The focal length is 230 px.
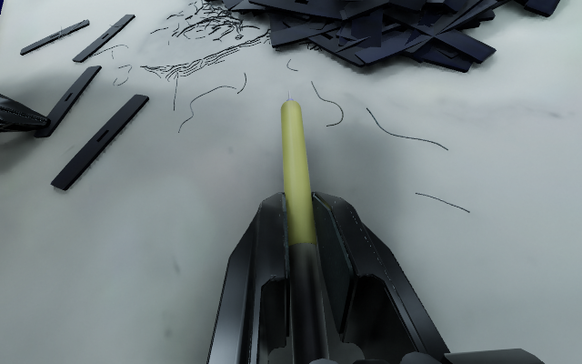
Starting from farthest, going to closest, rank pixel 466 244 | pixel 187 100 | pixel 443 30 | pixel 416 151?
pixel 187 100, pixel 443 30, pixel 416 151, pixel 466 244

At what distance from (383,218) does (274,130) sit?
87 mm

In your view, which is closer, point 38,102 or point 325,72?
point 325,72

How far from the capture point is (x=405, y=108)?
142 millimetres

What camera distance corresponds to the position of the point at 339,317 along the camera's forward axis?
63mm

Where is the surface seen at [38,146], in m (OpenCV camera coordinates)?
(-0.212, -0.029, 0.195)

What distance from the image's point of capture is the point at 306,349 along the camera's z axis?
68 mm

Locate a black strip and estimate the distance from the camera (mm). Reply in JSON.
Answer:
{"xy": [114, 128], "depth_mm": 183}

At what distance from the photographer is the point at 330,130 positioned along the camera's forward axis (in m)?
0.14

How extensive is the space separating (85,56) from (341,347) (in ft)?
1.19

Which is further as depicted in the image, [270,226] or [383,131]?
[383,131]

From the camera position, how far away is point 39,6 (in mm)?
399

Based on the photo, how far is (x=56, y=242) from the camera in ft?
0.47

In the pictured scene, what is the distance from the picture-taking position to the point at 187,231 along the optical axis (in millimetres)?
129

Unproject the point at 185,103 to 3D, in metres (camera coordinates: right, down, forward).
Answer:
(-0.084, -0.063, 0.187)

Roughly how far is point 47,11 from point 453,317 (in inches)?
24.93

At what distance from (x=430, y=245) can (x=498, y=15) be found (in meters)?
0.19

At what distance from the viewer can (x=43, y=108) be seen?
0.23 metres
